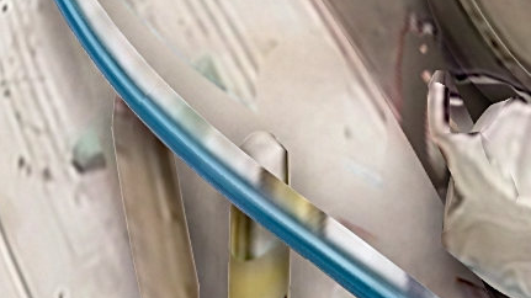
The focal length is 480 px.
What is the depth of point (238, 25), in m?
0.13
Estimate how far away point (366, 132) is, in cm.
12.8
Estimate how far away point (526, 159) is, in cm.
10.4
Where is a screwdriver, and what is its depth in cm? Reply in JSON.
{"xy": [142, 190], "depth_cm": 11.2}
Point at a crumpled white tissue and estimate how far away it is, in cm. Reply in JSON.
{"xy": [525, 171], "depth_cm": 10.2}
